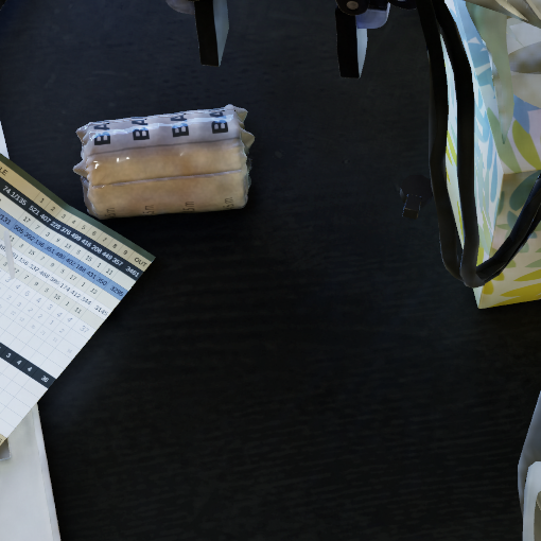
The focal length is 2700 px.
- i need the depth for the wrapped bandage roll located at (x=149, y=171)
- 1.29m
- Camera-to-striped paper located at (x=52, y=310) range?
- 1.29m
- Checking: how far is the surface at (x=512, y=319) from my camera right now?
- 1.31m
- How far is it from the surface at (x=277, y=262) over to the wrapped bandage roll located at (x=149, y=171)?
- 0.08m
- How far away does the surface at (x=413, y=395) sit from the point where this was shot?
- 1.29m
- For this image, determine the depth of the surface at (x=339, y=324).
- 1.31m
- In this picture, how far from the camera is the surface at (x=277, y=262)?
- 1.32m
